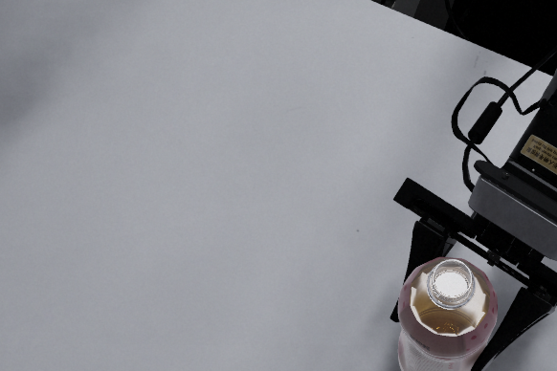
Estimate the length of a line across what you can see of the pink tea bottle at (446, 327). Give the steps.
True size ≈ 6.0 cm
Edge pixels: (401, 327), (493, 327)
Apparent size = 493 − 401 = 92 px
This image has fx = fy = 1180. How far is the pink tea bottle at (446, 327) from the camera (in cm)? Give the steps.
Distance from the camera = focal length × true size / apparent size = 1180 × 6.0 / 92 = 77.0 cm
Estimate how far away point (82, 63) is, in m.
1.044
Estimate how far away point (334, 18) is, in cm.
106.3
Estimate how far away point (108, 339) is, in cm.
94.1
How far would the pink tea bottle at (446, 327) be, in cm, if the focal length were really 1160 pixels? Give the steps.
Distance from the camera = focal length × true size / apparent size = 1160 × 6.0 / 92 = 75.7 cm
